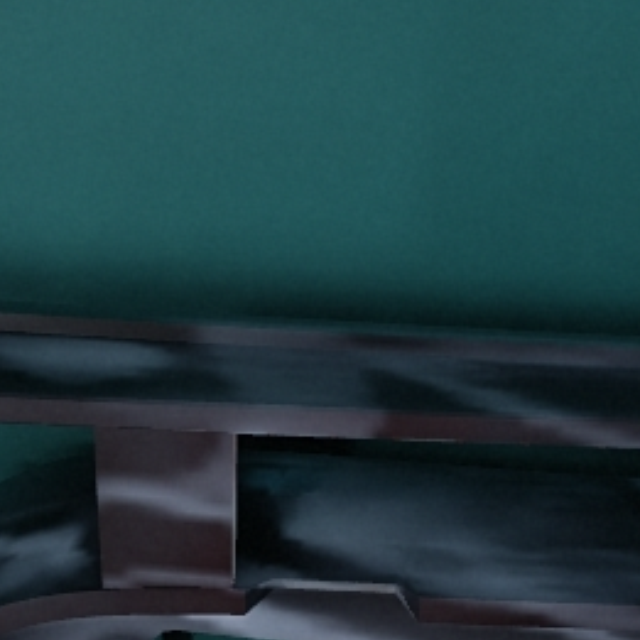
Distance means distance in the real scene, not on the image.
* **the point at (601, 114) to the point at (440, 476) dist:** 36 millimetres.
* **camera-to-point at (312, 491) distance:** 144 millimetres.
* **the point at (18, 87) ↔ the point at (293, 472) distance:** 42 millimetres.
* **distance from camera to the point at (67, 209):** 150 millimetres.
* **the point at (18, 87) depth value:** 146 millimetres.
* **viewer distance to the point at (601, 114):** 143 millimetres.
